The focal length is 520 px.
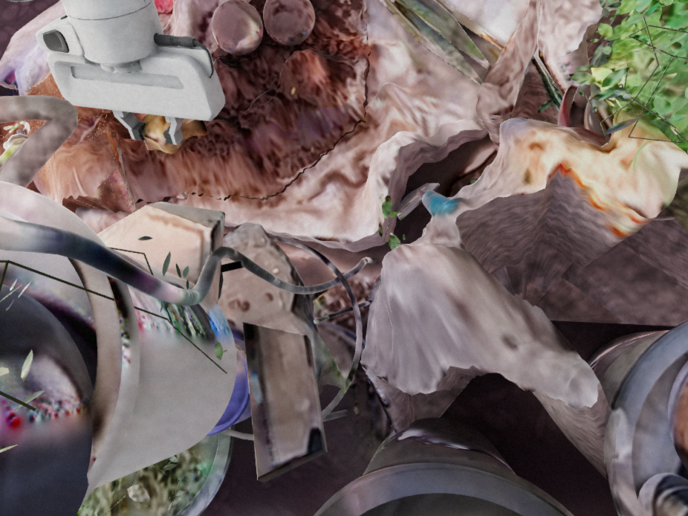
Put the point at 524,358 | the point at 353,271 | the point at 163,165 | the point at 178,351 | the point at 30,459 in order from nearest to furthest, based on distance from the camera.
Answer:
the point at 30,459
the point at 178,351
the point at 524,358
the point at 353,271
the point at 163,165

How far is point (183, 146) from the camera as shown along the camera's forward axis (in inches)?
27.95

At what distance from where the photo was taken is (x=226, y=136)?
2.332 ft

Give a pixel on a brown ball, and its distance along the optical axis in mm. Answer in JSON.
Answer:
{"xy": [288, 12], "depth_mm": 663}

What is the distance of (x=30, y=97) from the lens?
0.236 meters

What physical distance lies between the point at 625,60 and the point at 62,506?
48.5cm

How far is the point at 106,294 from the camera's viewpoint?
19.9 centimetres

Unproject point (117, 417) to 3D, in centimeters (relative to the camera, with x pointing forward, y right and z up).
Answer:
(19.5, -8.4, -5.9)

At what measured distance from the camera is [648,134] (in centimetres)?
40.1

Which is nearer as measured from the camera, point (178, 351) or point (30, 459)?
point (30, 459)

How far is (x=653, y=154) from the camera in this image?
15.44 inches

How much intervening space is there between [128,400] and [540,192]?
39.2 centimetres

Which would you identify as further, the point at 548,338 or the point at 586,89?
the point at 586,89

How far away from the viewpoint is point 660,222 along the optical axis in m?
0.544

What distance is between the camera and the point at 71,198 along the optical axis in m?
0.680

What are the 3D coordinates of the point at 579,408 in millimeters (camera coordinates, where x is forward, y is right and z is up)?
(417, 190, -121)

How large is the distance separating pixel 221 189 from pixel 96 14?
27.6 centimetres

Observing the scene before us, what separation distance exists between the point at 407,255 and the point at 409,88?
1.203 ft

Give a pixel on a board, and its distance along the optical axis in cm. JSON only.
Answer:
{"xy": [276, 435], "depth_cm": 35.8}
